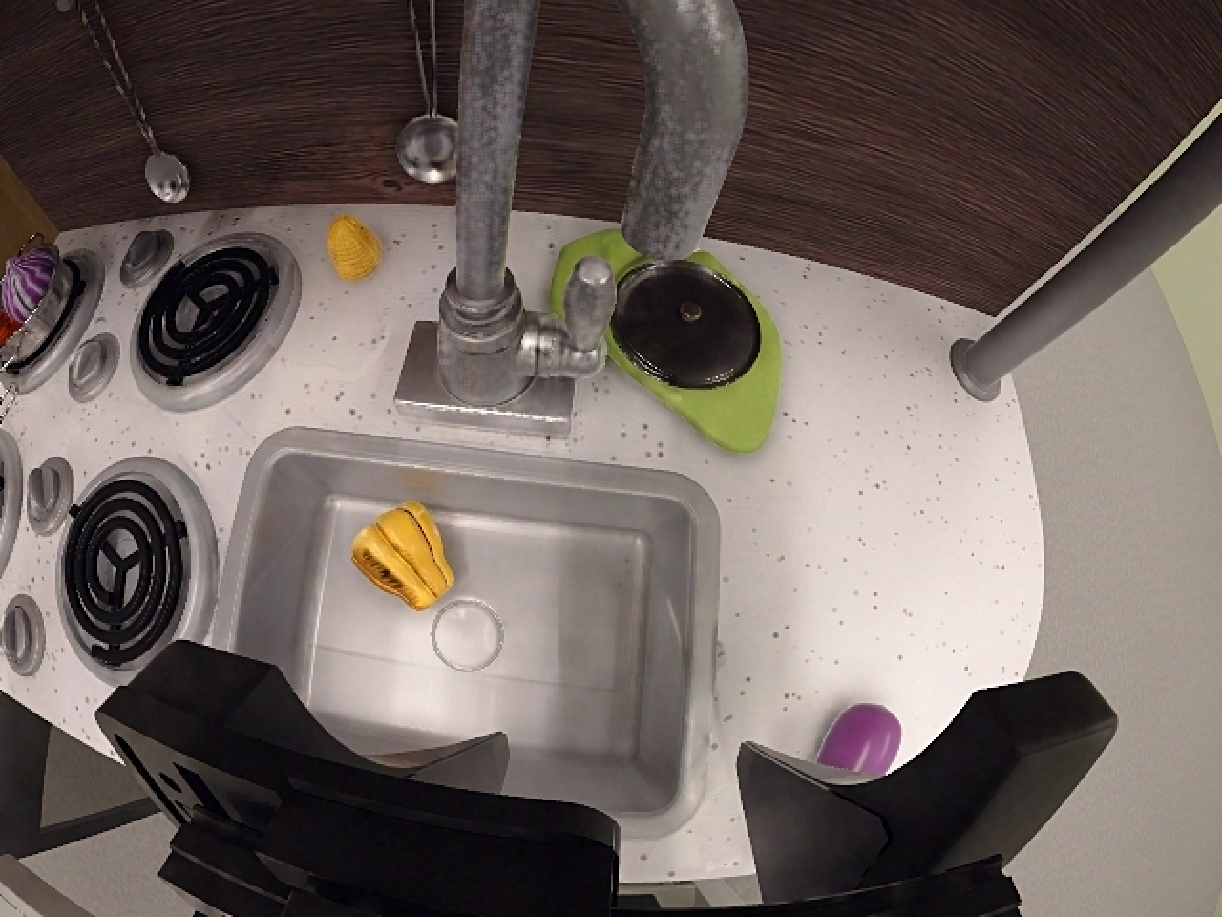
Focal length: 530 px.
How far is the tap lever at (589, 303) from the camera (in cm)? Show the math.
True size ~ 2.2 cm
Endpoints: (561, 303), (616, 303)
Apparent size = 616 - 561 = 55 px
Distance = focal length * true size / apparent size = 530 * 2.2 / 55 = 21.2 cm
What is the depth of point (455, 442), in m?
0.263
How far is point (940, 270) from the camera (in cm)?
32.8
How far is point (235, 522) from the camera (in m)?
0.226
